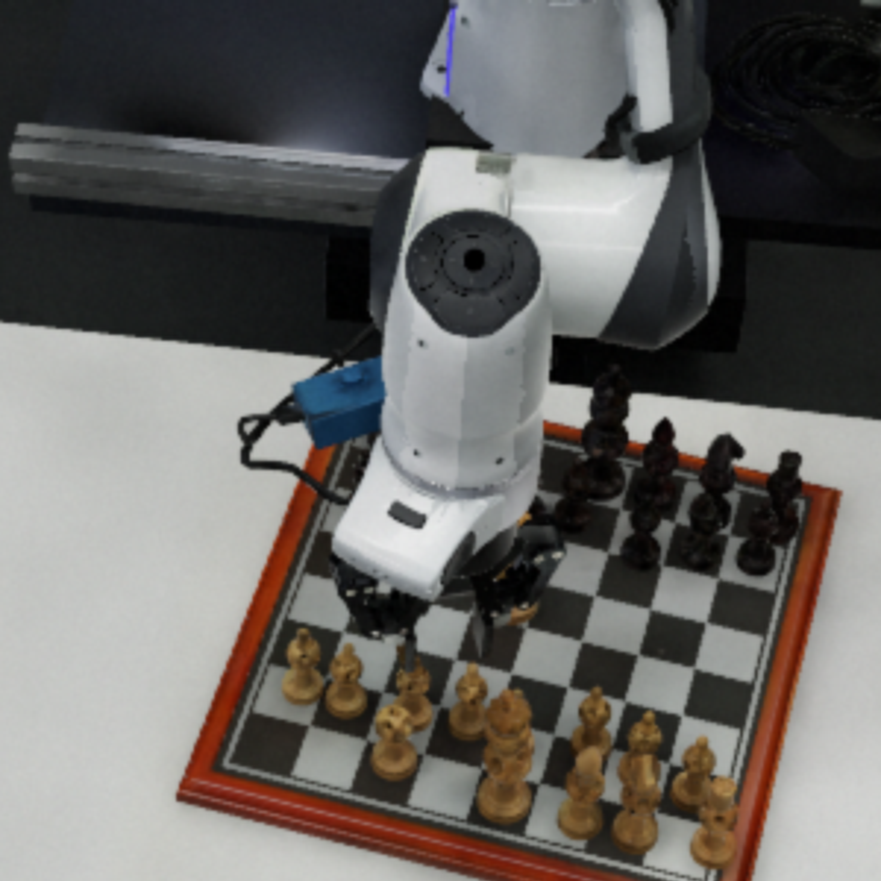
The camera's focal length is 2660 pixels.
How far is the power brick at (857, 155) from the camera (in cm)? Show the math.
True size ~ 6.1 cm
Endpoints: (853, 199), (862, 117)
Apparent size = sqrt((862 - 853)**2 + (199 - 117)**2) = 82 px
Depth = focal length * true size / apparent size = 2660 * 6.1 / 82 = 197.9 cm
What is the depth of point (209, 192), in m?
1.954
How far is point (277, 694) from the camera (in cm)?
175.9
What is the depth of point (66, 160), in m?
1.937
